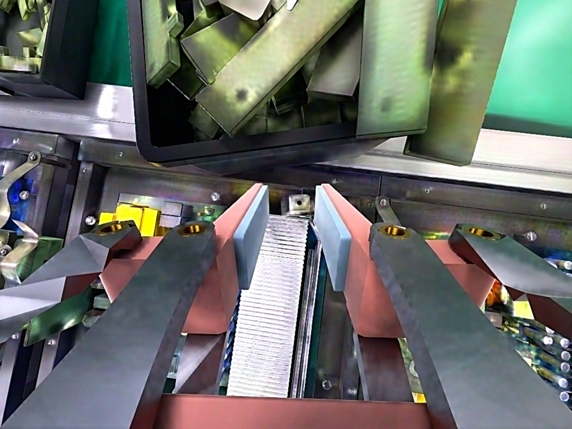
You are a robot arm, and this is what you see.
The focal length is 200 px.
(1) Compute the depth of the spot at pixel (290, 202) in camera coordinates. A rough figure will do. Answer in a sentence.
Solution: The distance from the camera to the spot at pixel (290, 202) is 15 centimeters.
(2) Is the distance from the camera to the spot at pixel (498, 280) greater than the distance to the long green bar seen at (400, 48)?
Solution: no
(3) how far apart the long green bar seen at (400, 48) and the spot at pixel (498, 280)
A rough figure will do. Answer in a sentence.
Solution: The estimated distance from the spot at pixel (498, 280) to the long green bar seen at (400, 48) is 9 centimeters.
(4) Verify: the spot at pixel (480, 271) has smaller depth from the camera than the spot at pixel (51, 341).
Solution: yes
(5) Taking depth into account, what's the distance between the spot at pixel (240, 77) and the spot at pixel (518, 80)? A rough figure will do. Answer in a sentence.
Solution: The distance from the spot at pixel (240, 77) to the spot at pixel (518, 80) is 27 centimeters.
